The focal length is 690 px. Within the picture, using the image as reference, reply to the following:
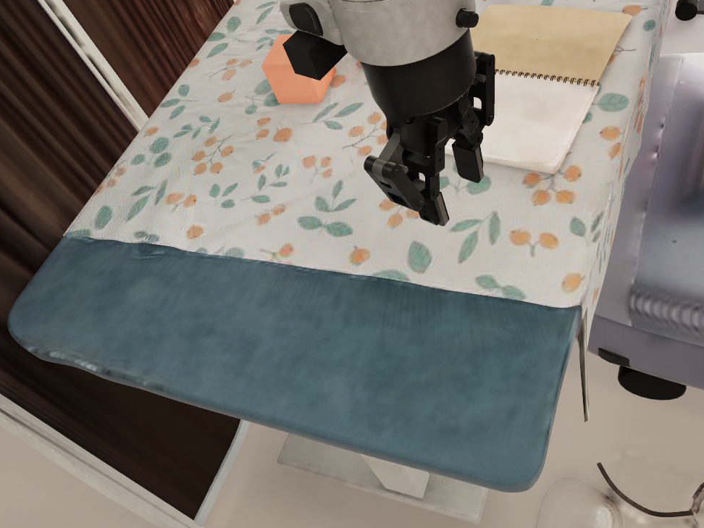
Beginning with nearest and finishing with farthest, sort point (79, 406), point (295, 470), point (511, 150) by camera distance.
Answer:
point (511, 150) → point (79, 406) → point (295, 470)

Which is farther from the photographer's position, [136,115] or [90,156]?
[136,115]

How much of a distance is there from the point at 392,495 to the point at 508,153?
0.80 m

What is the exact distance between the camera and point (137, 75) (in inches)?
47.37

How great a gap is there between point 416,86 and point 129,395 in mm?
879

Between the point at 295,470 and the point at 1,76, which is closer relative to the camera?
the point at 1,76

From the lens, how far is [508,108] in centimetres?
85.9

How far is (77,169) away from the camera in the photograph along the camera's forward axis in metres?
1.05

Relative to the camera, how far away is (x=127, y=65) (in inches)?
46.53

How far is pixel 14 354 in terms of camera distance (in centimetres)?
94.0

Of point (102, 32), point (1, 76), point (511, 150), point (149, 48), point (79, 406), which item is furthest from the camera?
point (149, 48)

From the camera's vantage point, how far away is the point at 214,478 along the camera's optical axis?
4.573ft

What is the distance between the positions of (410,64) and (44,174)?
2.374 feet

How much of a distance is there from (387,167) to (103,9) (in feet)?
2.79

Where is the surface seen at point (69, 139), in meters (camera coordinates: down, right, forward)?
(-0.189, -0.428, 1.041)

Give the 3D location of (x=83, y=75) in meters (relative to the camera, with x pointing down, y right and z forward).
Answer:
(-0.294, -0.419, 1.073)

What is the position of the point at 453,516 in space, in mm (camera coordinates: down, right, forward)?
(477, 191, 1300)

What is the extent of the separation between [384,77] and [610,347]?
2.964ft

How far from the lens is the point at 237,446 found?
1443mm

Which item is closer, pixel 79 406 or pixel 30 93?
pixel 30 93

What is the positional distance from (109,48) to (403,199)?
32.60 inches

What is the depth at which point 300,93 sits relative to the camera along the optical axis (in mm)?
984

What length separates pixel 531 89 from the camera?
86.3cm
